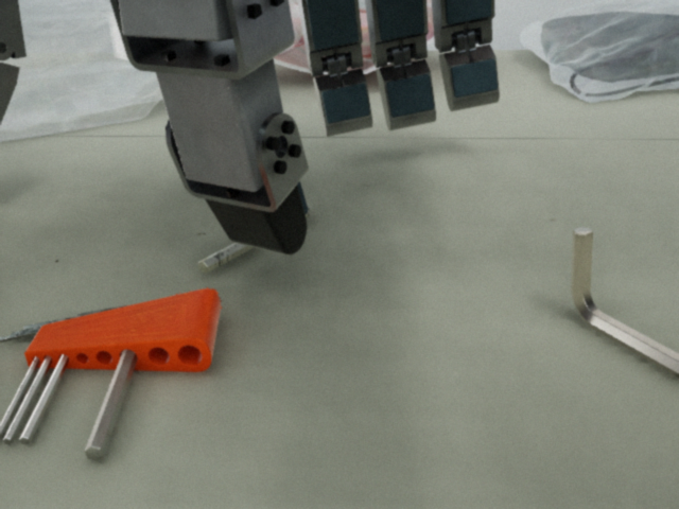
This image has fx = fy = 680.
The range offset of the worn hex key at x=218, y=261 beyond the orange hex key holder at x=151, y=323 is 5.3 cm.
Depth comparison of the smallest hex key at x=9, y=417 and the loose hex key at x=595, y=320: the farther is the loose hex key.
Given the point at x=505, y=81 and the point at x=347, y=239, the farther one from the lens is the point at x=505, y=81.
